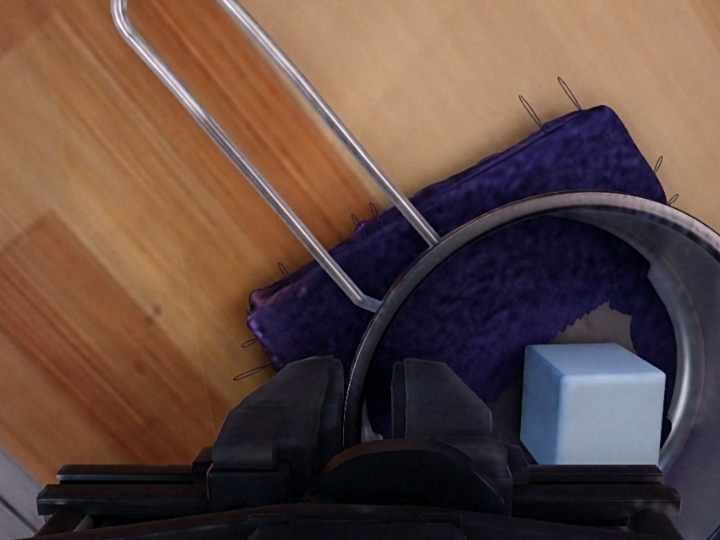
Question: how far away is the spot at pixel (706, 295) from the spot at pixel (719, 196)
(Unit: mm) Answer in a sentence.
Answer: Measured point to point, the spot at pixel (719, 196) and the spot at pixel (706, 295) are 39 mm apart.

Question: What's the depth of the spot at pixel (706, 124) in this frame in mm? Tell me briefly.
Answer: The depth of the spot at pixel (706, 124) is 173 mm.

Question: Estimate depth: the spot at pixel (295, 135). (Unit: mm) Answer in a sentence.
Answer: The distance between the lens and the spot at pixel (295, 135) is 164 mm.

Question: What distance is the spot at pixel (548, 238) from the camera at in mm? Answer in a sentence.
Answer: The photo places the spot at pixel (548, 238) at a depth of 157 mm.

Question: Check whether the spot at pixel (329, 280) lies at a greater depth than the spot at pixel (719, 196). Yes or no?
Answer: No.

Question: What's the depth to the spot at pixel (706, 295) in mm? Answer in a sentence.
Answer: The spot at pixel (706, 295) appears at a camera distance of 152 mm.

